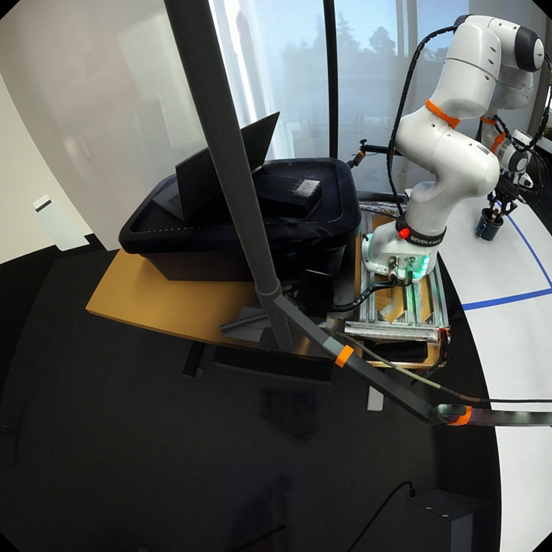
- Judge whether the laptop at column 205, row 187 lies more than 1000mm away from the camera. Return a boolean.
- False
- Which object, the spot at pixel column 502, row 230 or the spot at pixel column 433, row 148, has more distance to the camera?
- The spot at pixel column 502, row 230
- How far from the camera would you say the spot at pixel column 438, row 160 is?
- Around 391mm
- In terms of distance to the camera, which is greater: the spot at pixel column 448, row 170 or the spot at pixel column 242, row 358?
- The spot at pixel column 242, row 358
- Range to the spot at pixel column 161, row 241?
- Around 580mm
- What is the depth value of the spot at pixel column 299, row 193?
- Around 559mm
